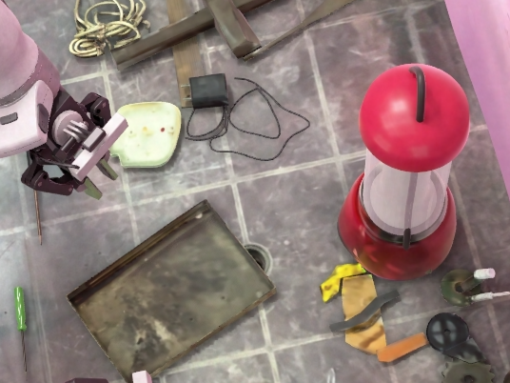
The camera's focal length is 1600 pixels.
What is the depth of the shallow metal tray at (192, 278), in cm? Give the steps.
Physical size ≈ 22.7 cm
Edges: (98, 344), (242, 243)
Size in the image = √((242 - 98)² + (344 - 243)²) = 176 px
Depth = focal length · physical size / size in the image = 1600 · 22.7 / 176 = 206.4 cm
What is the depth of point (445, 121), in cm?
174.1
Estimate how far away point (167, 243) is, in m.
2.091
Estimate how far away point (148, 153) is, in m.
2.147
